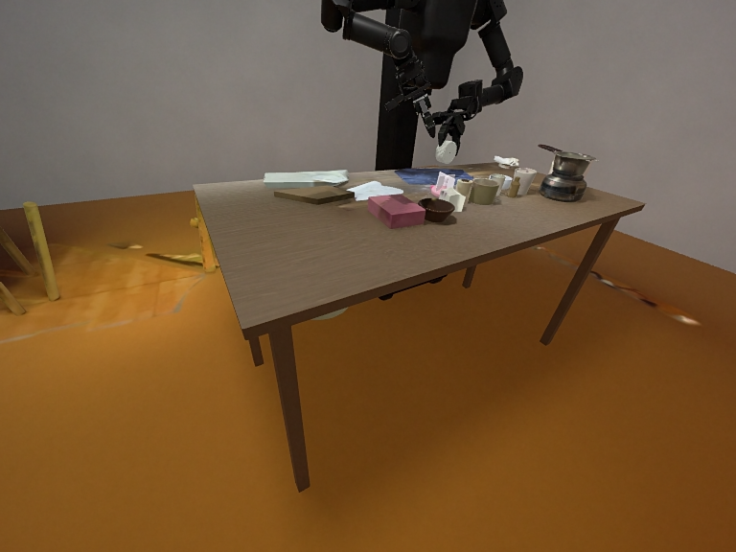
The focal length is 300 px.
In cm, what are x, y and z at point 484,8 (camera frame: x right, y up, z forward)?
(49.1, 112.9, 125.6)

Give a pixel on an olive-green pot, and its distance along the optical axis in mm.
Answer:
(485, 195), 1049 mm

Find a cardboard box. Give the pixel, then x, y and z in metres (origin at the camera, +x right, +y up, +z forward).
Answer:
[322,195], at (-0.154, 0.274, 1.006)

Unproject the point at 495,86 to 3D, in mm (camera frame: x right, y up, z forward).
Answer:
(585, 865, 1362)

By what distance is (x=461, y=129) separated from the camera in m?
1.26

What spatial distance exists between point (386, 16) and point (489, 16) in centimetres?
46.5

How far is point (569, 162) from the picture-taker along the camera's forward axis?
1.09 metres

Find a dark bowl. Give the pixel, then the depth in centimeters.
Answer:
(438, 206), 96.4 centimeters

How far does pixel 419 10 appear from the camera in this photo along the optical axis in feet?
3.79

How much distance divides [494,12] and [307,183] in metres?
1.09

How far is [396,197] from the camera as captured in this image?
949 millimetres

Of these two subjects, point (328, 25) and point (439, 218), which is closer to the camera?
point (439, 218)

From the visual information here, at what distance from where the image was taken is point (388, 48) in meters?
1.01

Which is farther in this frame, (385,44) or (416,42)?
(416,42)

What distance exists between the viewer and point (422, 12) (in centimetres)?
116.2

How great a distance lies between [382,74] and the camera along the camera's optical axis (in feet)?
5.03

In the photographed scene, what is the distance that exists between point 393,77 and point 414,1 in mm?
389

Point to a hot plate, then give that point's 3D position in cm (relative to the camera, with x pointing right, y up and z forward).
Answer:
(570,194), at (76.5, 30.9, 112.4)

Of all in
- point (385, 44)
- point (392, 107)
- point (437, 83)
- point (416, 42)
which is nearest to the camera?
point (385, 44)

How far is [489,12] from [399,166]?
73.3cm

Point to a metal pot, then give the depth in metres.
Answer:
(568,159), 1.089 metres

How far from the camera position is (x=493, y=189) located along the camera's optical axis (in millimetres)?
1037
